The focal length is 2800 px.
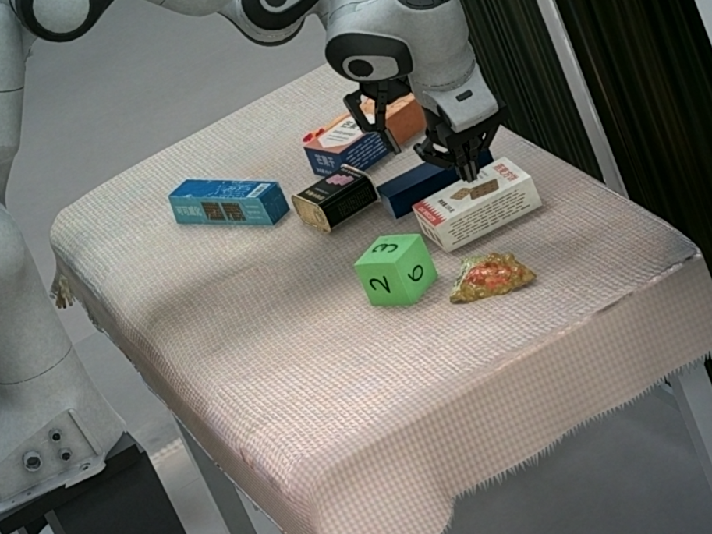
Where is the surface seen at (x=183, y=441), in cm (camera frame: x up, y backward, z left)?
(-28.0, -449.4, 27.7)

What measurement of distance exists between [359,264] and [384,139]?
0.787 feet

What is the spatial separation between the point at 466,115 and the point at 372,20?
0.559 feet

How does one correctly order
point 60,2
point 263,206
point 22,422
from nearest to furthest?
point 60,2, point 22,422, point 263,206

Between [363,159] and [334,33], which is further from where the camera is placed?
[363,159]

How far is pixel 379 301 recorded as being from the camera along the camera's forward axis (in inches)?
145.16

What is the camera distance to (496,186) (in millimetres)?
3762

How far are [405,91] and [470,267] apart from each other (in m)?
0.328

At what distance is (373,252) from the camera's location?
3682 millimetres

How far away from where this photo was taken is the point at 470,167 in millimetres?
3669

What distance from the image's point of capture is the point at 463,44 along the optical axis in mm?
3479

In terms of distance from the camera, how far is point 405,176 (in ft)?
12.892

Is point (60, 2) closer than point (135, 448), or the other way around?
point (60, 2)

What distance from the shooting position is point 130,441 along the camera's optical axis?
3.578 metres

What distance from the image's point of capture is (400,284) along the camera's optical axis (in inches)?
143.64

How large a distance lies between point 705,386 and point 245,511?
1146 mm

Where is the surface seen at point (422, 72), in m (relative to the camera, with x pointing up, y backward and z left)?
(0.243, -3.499, -0.083)
